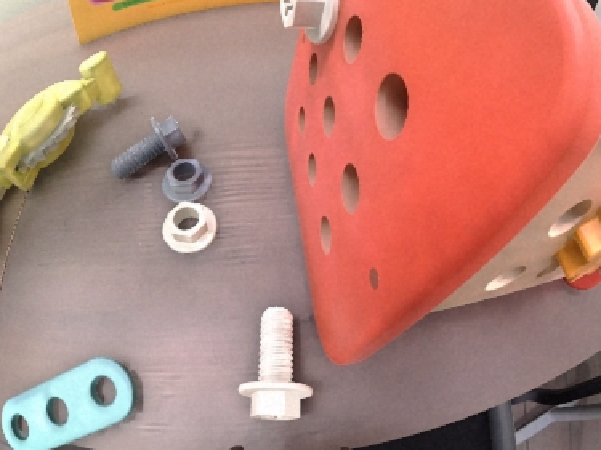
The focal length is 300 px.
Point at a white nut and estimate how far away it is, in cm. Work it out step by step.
Location: (204, 231)
Opposite edges: (185, 252), (194, 203)
Apparent size = sqrt((194 - 185)**2 + (252 - 203)**2) = 50 px
True size ~ 2.8 cm
Distance from the camera = focal length * true size / apparent size = 300 * 2.8 / 50 = 16.8 cm
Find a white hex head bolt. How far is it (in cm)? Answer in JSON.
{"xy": [281, 386], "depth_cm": 11.0}
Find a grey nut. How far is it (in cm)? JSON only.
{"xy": [201, 173], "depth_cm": 16.8}
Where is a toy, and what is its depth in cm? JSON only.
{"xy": [451, 100], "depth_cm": 4.2}
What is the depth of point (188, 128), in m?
0.199
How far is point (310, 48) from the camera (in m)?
0.120
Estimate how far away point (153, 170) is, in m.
0.180
